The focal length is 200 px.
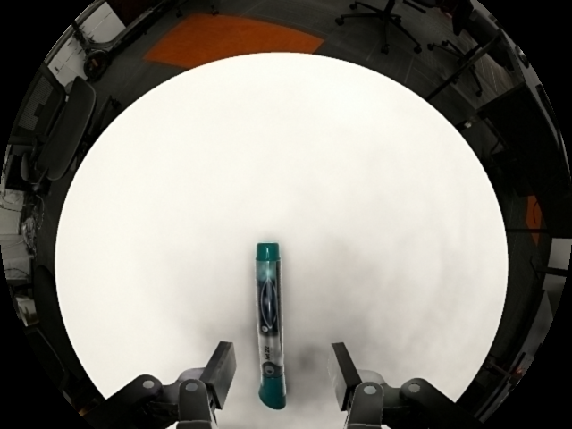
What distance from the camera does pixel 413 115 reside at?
5.10 inches

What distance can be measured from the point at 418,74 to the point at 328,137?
1500mm

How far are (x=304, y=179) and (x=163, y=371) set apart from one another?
0.211 m

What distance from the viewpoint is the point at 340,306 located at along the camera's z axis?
123 mm

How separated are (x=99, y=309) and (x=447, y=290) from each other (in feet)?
1.082

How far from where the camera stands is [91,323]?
0.117m

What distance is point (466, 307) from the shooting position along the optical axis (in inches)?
4.92

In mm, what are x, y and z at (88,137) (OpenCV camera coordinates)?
(-1106, -432, 645)

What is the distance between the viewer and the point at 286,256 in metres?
0.124

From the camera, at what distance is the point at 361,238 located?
0.410ft

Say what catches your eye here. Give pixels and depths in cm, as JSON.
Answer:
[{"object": "teal marker", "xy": [271, 263], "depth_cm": 10.8}, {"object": "office chair", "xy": [386, 14], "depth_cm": 78.9}]

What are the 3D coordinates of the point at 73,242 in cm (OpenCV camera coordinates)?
(-22.2, 2.9, 12.0)

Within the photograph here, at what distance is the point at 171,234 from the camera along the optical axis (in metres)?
0.123

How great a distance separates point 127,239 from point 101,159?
0.085m

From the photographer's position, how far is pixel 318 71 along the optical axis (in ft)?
0.424
